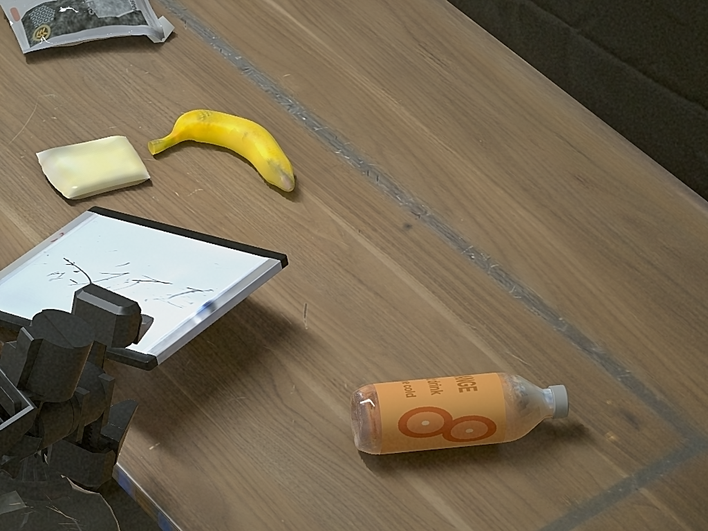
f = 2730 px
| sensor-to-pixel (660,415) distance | 9 feet |
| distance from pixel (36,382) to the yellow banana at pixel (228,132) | 2 feet |
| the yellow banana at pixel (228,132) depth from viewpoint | 10 feet |
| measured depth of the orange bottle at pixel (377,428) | 9 feet |
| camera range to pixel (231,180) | 10 feet |
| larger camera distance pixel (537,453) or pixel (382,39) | pixel (382,39) |
